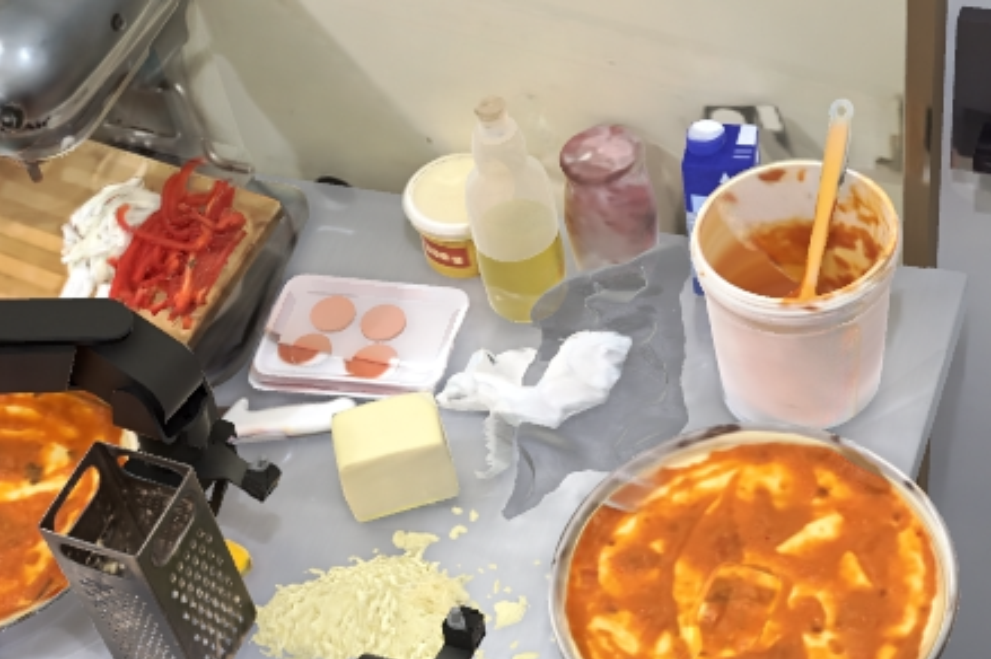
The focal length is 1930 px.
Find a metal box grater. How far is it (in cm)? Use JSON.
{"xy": [100, 558], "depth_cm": 164.6}
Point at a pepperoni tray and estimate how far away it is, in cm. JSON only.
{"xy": [305, 339], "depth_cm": 190.1}
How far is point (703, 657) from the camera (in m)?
1.62
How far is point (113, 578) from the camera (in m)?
1.56
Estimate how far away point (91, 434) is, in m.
1.84
